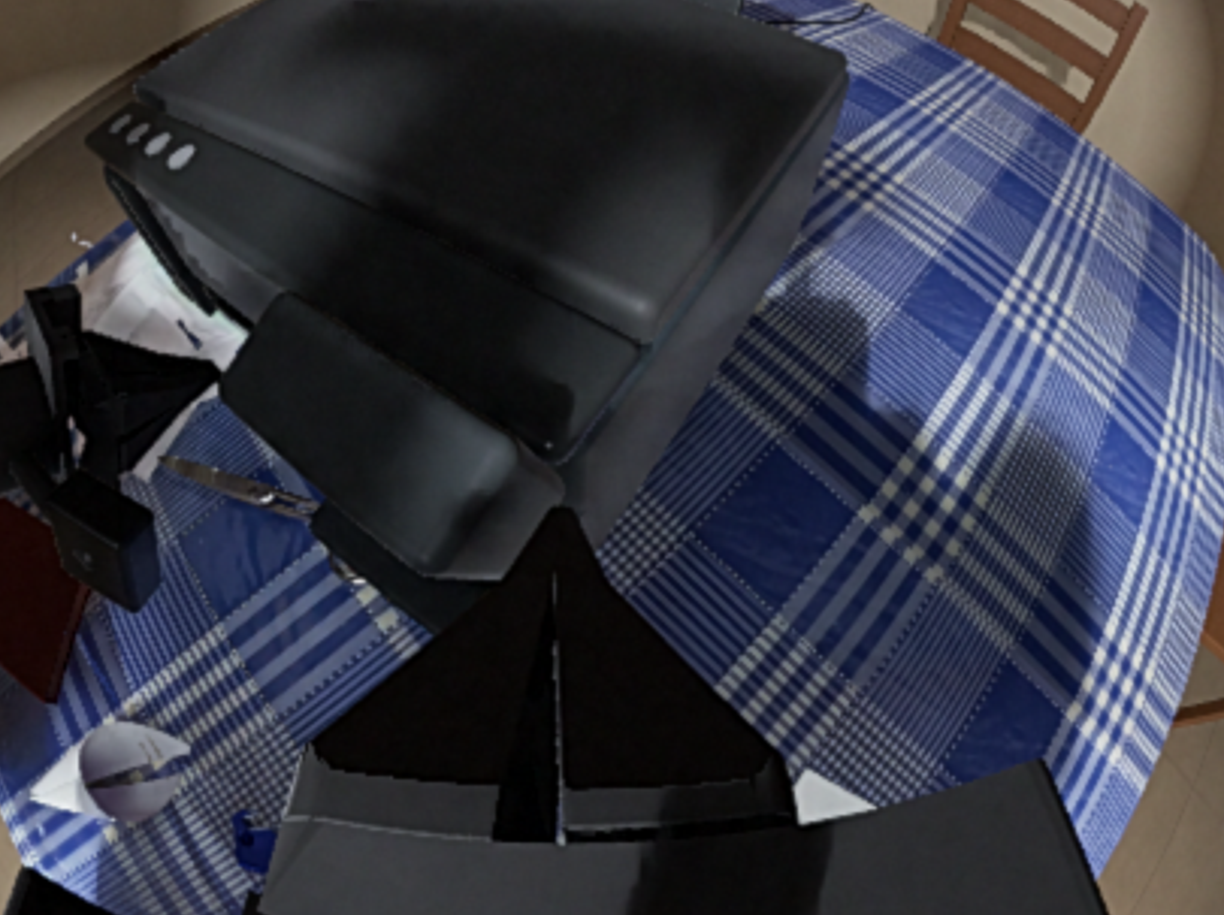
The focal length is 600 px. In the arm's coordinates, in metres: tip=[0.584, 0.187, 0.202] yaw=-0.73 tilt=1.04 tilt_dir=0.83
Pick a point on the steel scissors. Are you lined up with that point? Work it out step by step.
Steel scissors: at (255, 490)
Going straight down, the gripper lands at: (573, 639)
Error right in the picture ≈ -0.179 m
Error up in the picture ≈ 0.072 m
Picture right, in the arm's axes = (cos(yaw), sin(yaw)) = (cos(-0.73), sin(-0.73)) = (0.745, -0.667)
Picture up, in the arm's axes = (-sin(yaw), cos(yaw)) = (0.667, 0.745)
Move = error right * picture right + error up * picture up = -0.179 * (0.745, -0.667) + 0.072 * (0.667, 0.745) = (-0.085, 0.173) m
New position = tip + move = (0.584, 0.187) + (-0.085, 0.173) = (0.499, 0.360) m
Distance to move = sqrt((-0.085)^2 + 0.173^2) = 0.193 m
Lined up (within 0.02 m)? 0.193 >= 0.02, so no
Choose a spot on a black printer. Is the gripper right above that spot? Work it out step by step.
Black printer: at (608, 143)
Going straight down, the gripper lands at: (573, 639)
Error right in the picture ≈ 0.016 m
Error up in the picture ≈ 0.131 m
Picture right, in the arm's axes = (cos(yaw), sin(yaw)) = (cos(-0.73), sin(-0.73)) = (0.745, -0.667)
Picture up, in the arm's axes = (-sin(yaw), cos(yaw)) = (0.667, 0.745)
Move = error right * picture right + error up * picture up = 0.016 * (0.745, -0.667) + 0.131 * (0.667, 0.745) = (0.099, 0.087) m
New position = tip + move = (0.584, 0.187) + (0.099, 0.087) = (0.683, 0.274) m
Distance to move = sqrt(0.099^2 + 0.087^2) = 0.132 m
Lined up (within 0.02 m)? 0.132 >= 0.02, so no
